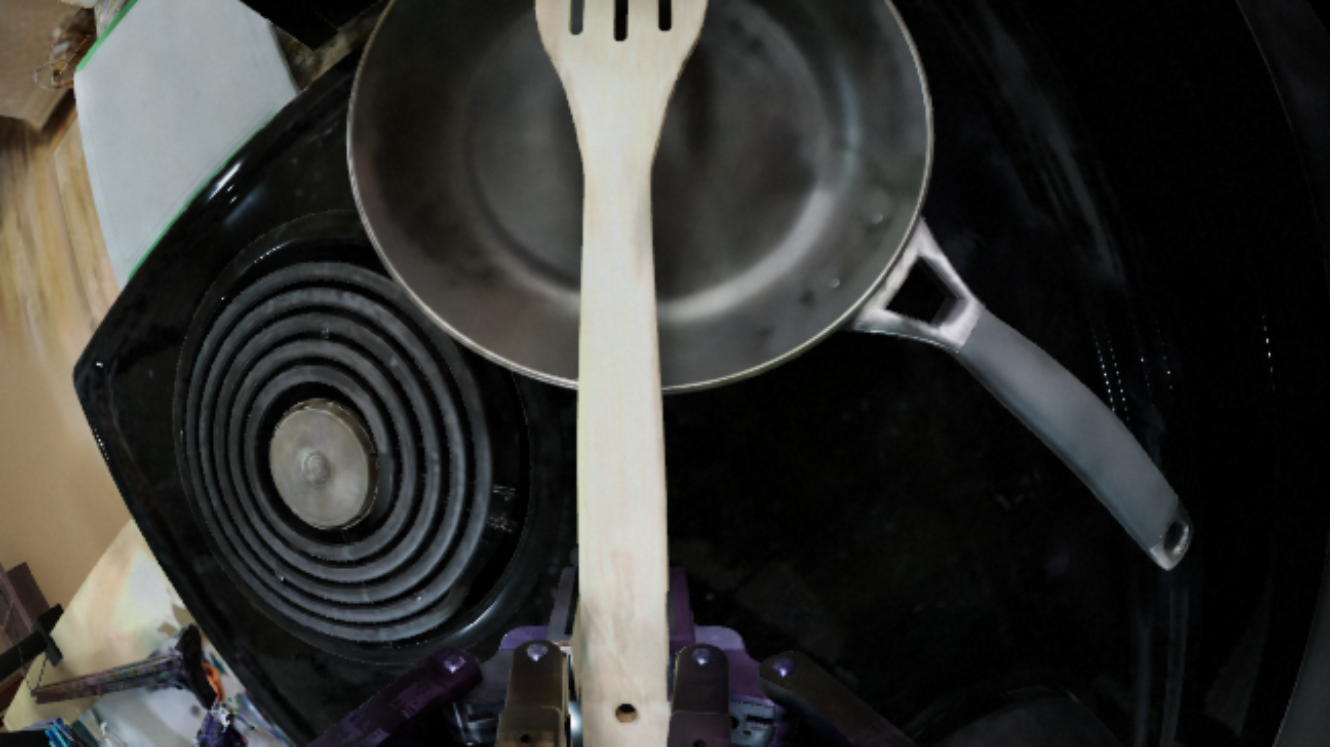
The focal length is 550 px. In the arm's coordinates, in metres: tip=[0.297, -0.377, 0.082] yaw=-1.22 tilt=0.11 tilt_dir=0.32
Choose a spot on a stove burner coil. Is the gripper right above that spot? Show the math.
Stove burner coil: at (331, 464)
Spot straight below the gripper: (632, 505)
Gap right in the image ≈ -0.141 m
Gap up in the image ≈ 0.023 m
Image right, in the arm's axes = (cos(yaw), sin(yaw)) = (cos(-1.22), sin(-1.22)) = (0.344, -0.939)
Image up, in the arm's axes = (-sin(yaw), cos(yaw)) = (0.939, 0.344)
Move = gap right × image right + gap up × image up = -0.141 × (0.344, -0.939) + 0.023 × (0.939, 0.344) = (-0.027, 0.140) m
New position = tip + move = (0.297, -0.377) + (-0.027, 0.140) = (0.270, -0.237) m
Distance to move = √((-0.027)² + 0.140²) = 0.143 m
Lined up (within 0.02 m)? 0.143 ≥ 0.02, so no
